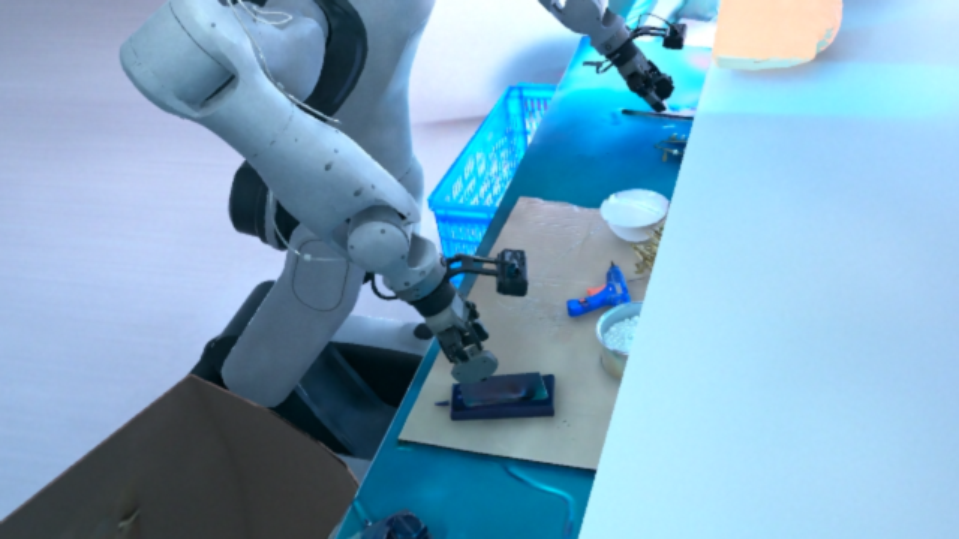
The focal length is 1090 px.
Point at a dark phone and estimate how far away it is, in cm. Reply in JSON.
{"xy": [525, 387], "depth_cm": 156.0}
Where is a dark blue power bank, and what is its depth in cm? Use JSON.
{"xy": [505, 412], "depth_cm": 154.7}
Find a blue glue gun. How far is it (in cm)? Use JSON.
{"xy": [588, 304], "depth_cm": 171.8}
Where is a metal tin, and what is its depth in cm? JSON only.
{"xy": [615, 367], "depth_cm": 158.5}
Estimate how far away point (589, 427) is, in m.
1.526
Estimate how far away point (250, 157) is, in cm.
120.4
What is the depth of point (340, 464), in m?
1.569
